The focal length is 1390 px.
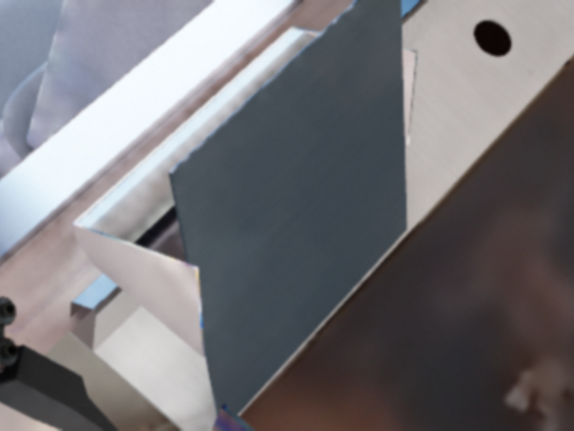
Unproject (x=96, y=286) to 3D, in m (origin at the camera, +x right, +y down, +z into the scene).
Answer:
(-0.077, 0.029, 0.559)

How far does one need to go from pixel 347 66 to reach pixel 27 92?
92.2 cm

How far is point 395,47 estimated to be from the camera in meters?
0.57

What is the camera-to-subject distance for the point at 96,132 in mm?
637

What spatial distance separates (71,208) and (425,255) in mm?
165

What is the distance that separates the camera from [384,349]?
24.12 inches

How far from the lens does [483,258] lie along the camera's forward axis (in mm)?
648

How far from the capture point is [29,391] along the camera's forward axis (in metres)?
0.45

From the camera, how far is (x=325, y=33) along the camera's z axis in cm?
51.6

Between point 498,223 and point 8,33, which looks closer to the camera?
point 498,223

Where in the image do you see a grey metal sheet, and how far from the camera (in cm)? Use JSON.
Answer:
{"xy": [328, 202], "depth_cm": 57.4}

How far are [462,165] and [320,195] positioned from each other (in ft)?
0.44

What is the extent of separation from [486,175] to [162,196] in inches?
7.45

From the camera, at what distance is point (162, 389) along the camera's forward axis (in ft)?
1.90

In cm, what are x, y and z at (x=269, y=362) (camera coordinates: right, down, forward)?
(-0.7, 6.3, 59.0)

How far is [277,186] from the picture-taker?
0.53 meters

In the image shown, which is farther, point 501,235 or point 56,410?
point 501,235

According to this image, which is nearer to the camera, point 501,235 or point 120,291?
point 120,291
